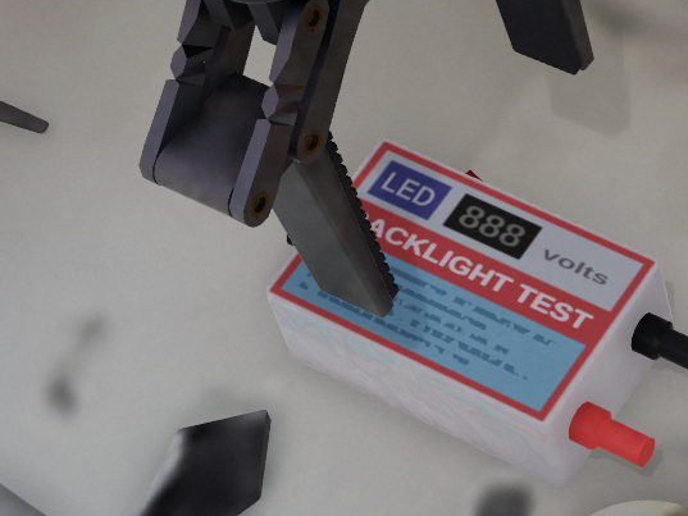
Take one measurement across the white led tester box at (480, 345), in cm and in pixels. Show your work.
Physical span ≈ 6.3 cm
Edge pixels: (439, 430), (546, 210)
Span in pixels = √((546 − 439)² + (430 − 210)²) = 245 px
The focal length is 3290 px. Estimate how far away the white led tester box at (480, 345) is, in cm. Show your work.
Depth = focal length × physical span / span in pixels = 3290 × 6.3 / 245 = 84.6 cm
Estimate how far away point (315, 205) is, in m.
0.76
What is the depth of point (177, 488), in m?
0.85
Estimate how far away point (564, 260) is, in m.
0.85
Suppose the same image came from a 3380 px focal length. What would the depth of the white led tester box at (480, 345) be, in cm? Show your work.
Depth = focal length × physical span / span in pixels = 3380 × 6.3 / 245 = 86.9 cm
